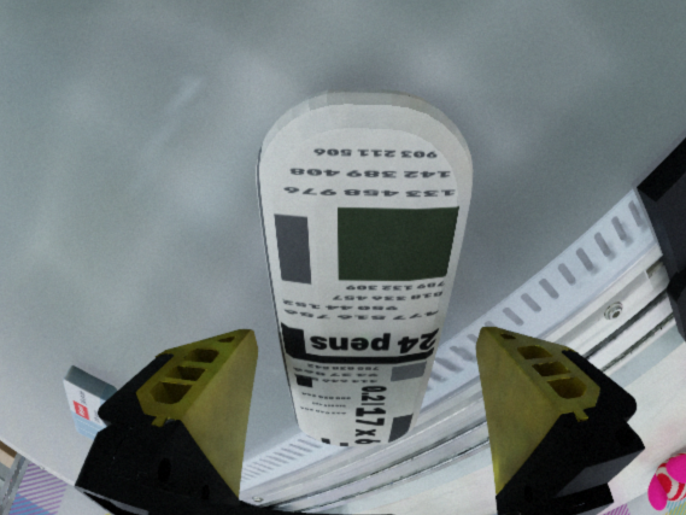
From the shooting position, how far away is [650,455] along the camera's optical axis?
12.42 inches

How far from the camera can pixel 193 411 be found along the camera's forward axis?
0.083 meters

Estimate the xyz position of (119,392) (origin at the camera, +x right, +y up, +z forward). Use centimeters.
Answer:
(-6.2, -3.8, 8.3)

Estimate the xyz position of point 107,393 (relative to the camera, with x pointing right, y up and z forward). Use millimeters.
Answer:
(-154, -89, 191)

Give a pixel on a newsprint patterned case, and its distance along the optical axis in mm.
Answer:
(350,229), 94 mm

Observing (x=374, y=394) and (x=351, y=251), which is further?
(x=374, y=394)

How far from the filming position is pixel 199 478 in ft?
0.264

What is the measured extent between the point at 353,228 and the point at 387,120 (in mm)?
29

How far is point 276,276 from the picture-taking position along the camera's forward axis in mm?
108

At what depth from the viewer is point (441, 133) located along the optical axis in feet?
0.272

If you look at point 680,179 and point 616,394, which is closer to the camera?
point 616,394

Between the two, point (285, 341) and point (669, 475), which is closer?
point (285, 341)

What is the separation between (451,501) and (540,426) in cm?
32.3

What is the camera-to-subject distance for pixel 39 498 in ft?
1.268

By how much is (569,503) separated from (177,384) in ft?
0.371

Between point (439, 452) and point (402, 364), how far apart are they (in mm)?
162

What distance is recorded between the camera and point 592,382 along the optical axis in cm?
8.2

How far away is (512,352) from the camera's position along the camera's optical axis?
0.107 metres
